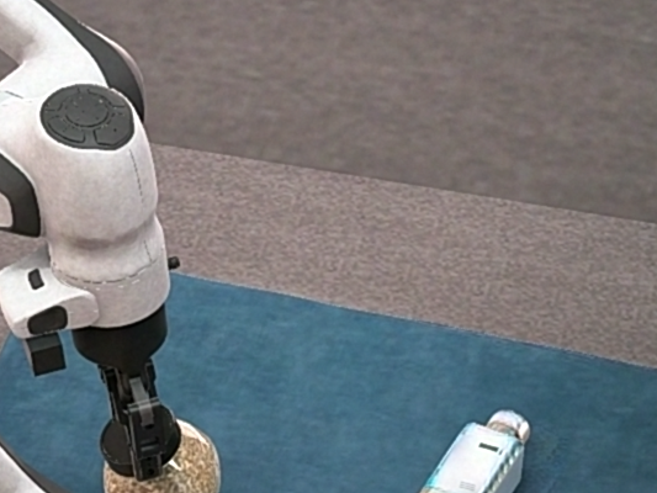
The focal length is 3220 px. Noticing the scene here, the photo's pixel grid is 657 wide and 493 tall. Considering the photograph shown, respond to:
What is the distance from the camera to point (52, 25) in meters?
2.494

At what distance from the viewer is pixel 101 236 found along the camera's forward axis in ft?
7.854

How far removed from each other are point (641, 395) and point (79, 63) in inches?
31.42

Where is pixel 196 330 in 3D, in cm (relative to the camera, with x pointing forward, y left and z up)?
(308.3, 12.6, -8.1)

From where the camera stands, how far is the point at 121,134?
7.762ft

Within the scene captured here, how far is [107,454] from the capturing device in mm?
2581

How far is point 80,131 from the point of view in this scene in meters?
2.358

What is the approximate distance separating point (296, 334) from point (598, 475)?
13.06 inches

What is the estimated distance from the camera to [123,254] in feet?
7.926

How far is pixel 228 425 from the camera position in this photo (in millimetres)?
2980

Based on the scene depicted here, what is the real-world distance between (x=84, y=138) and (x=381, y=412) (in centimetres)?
72.1

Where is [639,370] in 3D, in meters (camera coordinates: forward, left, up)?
(3.069, -0.294, -0.117)

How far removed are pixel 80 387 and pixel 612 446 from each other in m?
0.496

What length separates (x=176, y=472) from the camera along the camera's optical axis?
2.577m

